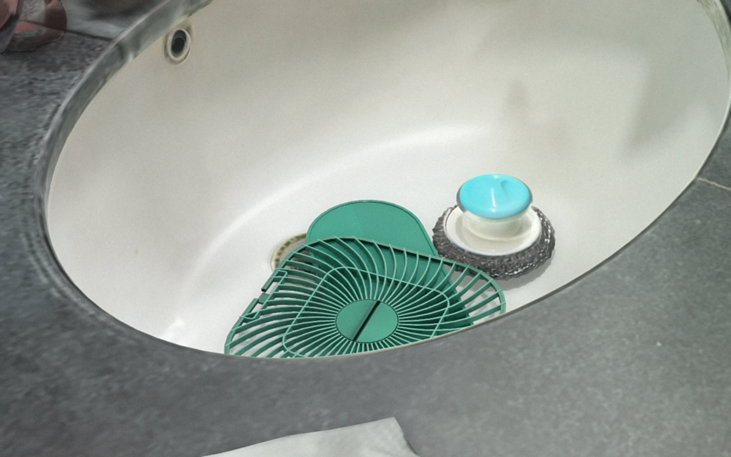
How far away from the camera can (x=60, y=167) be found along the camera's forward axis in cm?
72.1

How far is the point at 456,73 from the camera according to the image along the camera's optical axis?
970mm

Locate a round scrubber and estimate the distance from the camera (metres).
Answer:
[480, 238], 0.844 metres

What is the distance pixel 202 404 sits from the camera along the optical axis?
0.512 metres

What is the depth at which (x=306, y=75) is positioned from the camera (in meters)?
0.929

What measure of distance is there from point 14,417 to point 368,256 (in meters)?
0.378

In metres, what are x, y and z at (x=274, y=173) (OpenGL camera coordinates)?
(-0.071, 0.043, -0.927)

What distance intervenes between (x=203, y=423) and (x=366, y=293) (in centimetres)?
31.8

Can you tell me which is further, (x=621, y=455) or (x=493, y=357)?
(x=493, y=357)

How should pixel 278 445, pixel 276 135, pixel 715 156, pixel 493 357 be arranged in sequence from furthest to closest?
1. pixel 276 135
2. pixel 715 156
3. pixel 493 357
4. pixel 278 445

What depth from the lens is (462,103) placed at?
3.184 feet

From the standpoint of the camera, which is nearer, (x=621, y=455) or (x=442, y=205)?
(x=621, y=455)

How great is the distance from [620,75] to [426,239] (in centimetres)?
20.5

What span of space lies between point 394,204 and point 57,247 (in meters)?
0.277

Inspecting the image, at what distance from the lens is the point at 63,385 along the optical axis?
20.49 inches

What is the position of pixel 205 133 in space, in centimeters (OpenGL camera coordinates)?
(-11.8, 7.0, -87.7)

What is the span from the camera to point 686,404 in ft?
1.675

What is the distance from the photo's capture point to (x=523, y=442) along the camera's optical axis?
0.495 meters
